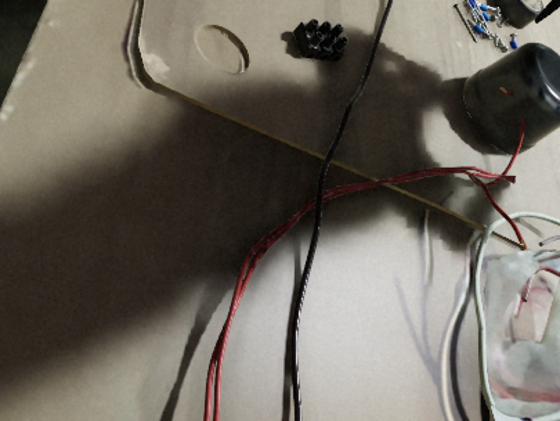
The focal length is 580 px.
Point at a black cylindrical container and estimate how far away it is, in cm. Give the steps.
Location: (551, 89)
Edges: (498, 59), (548, 135)
Size in the image = √((548 - 498)² + (135 - 59)²) = 91 px
True size ≈ 6.8 cm
Distance from the camera = focal length · true size / size in the image = 580 · 6.8 / 91 = 43.3 cm
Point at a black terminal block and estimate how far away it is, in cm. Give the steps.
Location: (324, 36)
Edges: (294, 35), (346, 44)
Size in the image = √((346 - 294)² + (44 - 35)²) = 53 px
True size ≈ 3.4 cm
Distance from the camera = focal length · true size / size in the image = 580 · 3.4 / 53 = 37.2 cm
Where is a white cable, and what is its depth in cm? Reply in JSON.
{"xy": [476, 284], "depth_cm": 35.7}
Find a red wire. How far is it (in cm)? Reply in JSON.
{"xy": [212, 364], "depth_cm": 24.0}
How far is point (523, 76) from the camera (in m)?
0.406
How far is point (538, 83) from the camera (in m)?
0.402
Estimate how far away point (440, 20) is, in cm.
47.4
